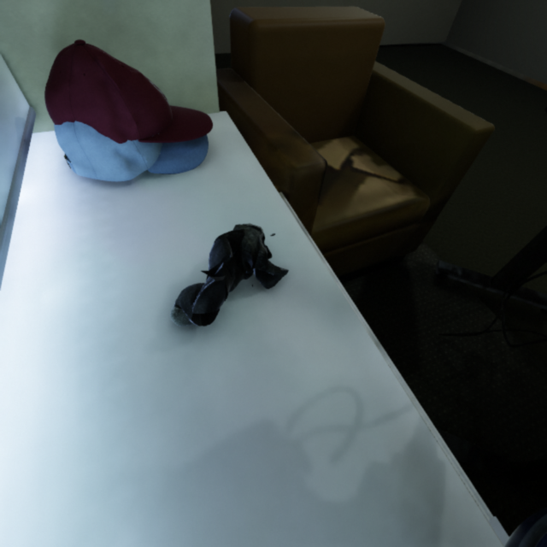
How much further away from here is the spot at x=400, y=132 than the black sock at x=243, y=254 (inches)?
32.3 inches

How much further away from here is the spot at x=541, y=476 than the spot at x=54, y=495 (inches)?
21.0 inches

How much further away from here is the light blue cap at x=110, y=160 than the spot at x=330, y=544 (inches)?
9.4 inches

Please tell me the depth of the spot at x=91, y=289 as seen from the camera. [inches]
14.8 inches

What depth would a depth sensor at the camera report for the spot at x=173, y=298 (inches)?
14.7 inches

What distance is the spot at x=110, y=224 from the camera at (inches)?
17.8 inches

So how far is the light blue cap at x=110, y=160 from the spot at x=91, y=289 (inches)?
9.0 inches

